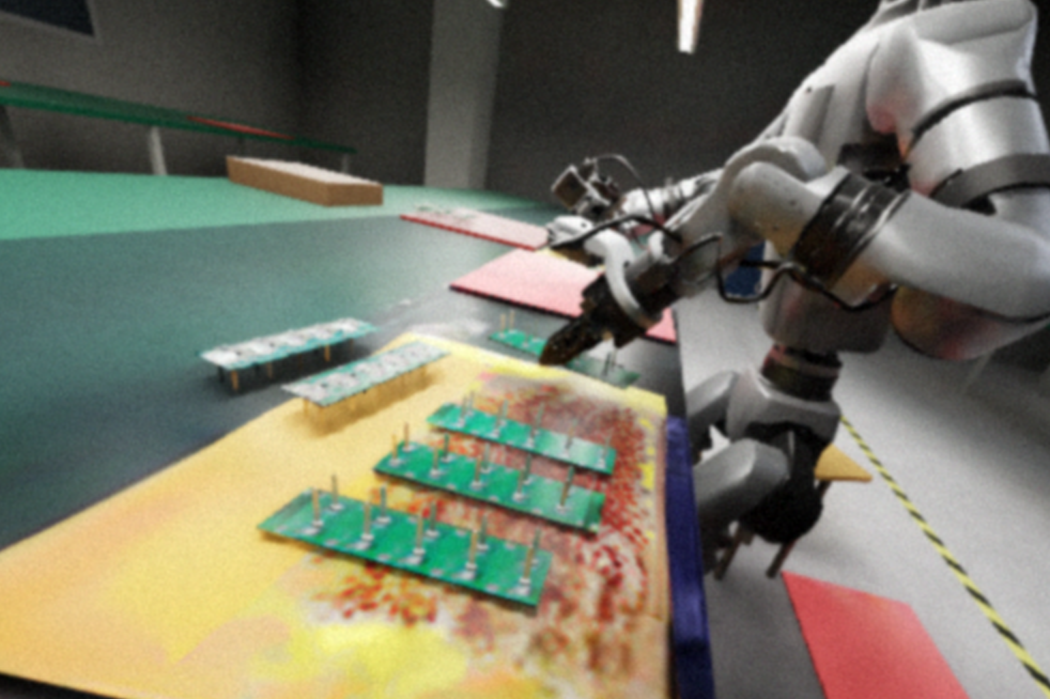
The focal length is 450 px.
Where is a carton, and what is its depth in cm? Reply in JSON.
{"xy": [300, 178], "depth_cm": 116.5}
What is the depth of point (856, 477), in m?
1.109
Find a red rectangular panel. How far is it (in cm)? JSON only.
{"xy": [886, 674], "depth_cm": 112.9}
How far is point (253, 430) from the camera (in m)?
0.323
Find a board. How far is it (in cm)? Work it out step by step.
Location: (518, 430)
Endpoints: (442, 404), (615, 453)
Size in the image = sqrt((615 - 442)**2 + (453 - 404)**2) = 180 px
Actual size ~ 15.5 cm
Depth = focal length * actual size / size in the image = 450 * 15.5 / 180 = 38.8 cm
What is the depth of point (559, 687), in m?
0.198
